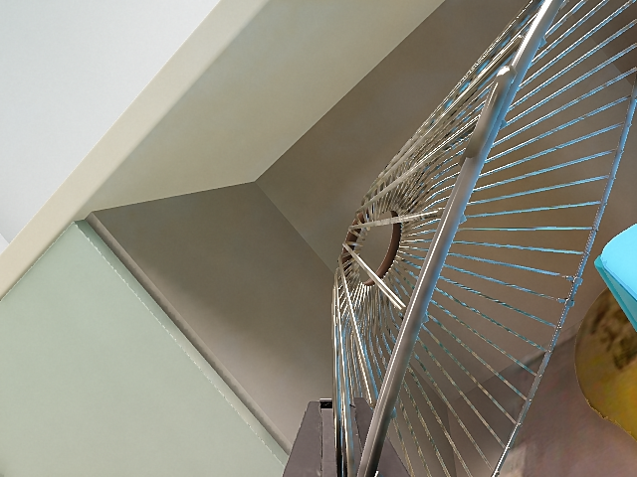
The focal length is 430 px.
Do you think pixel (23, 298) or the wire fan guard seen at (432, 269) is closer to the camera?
the wire fan guard seen at (432, 269)
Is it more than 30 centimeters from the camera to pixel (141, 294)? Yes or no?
yes
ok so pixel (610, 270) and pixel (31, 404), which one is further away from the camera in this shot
pixel (31, 404)
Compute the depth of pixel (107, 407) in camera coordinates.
about 50.9 centimeters
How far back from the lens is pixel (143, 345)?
about 48.3 centimeters
